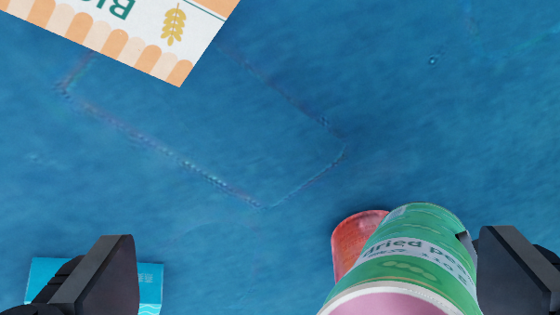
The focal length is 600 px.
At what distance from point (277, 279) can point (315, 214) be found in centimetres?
12.5

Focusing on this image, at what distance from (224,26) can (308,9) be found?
0.214 ft

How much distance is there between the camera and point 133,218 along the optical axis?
600 mm

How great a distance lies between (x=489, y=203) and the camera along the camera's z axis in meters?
0.66

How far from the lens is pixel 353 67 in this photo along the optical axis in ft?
1.63

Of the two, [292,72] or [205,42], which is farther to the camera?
[292,72]

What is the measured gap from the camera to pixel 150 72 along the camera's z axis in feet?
1.38

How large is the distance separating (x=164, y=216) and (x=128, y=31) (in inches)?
10.04

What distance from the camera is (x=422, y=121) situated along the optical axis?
55.1 cm

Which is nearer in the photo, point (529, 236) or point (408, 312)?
point (408, 312)

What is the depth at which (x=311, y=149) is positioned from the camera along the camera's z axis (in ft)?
1.84

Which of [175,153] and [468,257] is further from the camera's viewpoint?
[175,153]

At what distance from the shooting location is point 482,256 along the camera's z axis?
14.4cm

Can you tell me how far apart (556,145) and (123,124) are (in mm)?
424

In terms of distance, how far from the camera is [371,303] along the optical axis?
21.2 cm

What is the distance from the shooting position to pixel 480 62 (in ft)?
1.67

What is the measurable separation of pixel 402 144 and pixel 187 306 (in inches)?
13.46

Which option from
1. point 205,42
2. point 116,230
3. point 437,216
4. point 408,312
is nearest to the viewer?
point 408,312

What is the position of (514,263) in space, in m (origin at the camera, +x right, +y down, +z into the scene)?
(0.049, 0.022, 0.123)

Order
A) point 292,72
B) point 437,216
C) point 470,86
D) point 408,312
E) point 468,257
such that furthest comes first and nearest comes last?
point 470,86, point 292,72, point 437,216, point 468,257, point 408,312

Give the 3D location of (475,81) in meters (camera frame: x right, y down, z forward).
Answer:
(0.172, -0.067, 0.524)

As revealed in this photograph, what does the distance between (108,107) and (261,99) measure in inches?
5.02

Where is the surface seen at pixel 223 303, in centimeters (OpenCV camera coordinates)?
(-7.0, 18.0, 73.6)
